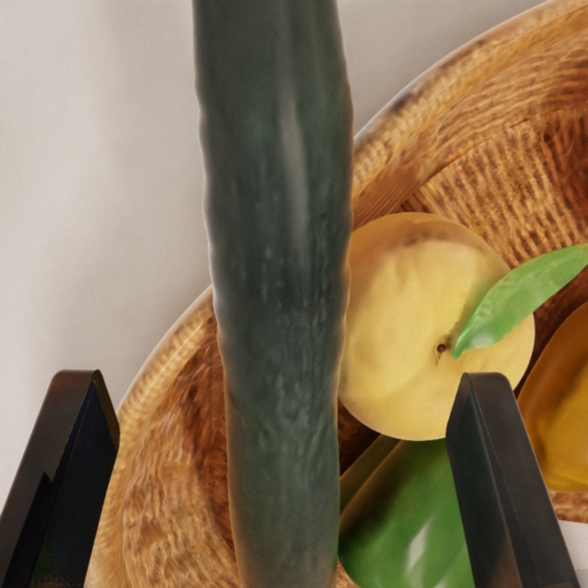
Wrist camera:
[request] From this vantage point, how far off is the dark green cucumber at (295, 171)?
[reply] Approximately 119 mm.
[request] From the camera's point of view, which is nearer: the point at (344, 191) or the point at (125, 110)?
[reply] Pretty sure it's the point at (344, 191).
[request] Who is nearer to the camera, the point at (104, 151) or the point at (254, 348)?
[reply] The point at (254, 348) sits closer.
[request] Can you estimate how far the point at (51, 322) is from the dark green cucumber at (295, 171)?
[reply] Roughly 157 mm in a straight line.
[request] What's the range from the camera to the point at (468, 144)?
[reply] Somewhere near 242 mm.
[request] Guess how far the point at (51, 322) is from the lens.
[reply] It's about 235 mm away.
